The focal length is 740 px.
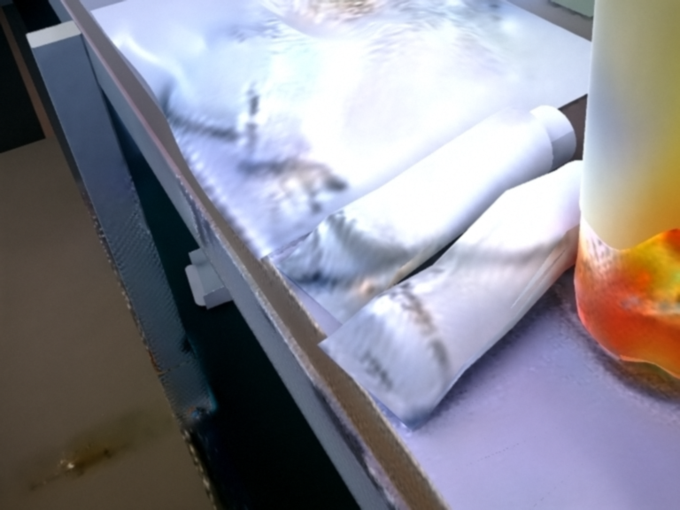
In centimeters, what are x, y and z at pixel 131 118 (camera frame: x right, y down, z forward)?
(-14.0, -9.2, 49.8)

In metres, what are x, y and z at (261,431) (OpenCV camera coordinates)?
(-0.089, 0.202, 0.846)

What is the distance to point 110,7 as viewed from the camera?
0.58 metres

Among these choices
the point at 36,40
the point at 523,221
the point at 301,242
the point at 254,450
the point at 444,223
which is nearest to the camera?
the point at 523,221

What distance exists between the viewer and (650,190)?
18.7 cm

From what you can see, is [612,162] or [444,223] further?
[444,223]

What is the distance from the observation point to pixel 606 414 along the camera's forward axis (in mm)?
221

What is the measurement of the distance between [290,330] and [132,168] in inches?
45.27

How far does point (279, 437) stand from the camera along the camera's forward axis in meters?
0.84

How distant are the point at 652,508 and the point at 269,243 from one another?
6.82 inches

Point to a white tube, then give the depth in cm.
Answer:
(468,294), 24.7 cm

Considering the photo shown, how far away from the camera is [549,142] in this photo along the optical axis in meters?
0.30

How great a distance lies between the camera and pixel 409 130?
0.34 metres

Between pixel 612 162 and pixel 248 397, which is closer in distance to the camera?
pixel 612 162

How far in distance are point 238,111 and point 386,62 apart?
7.9 cm

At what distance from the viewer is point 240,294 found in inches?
13.83

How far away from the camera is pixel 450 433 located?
0.733 ft
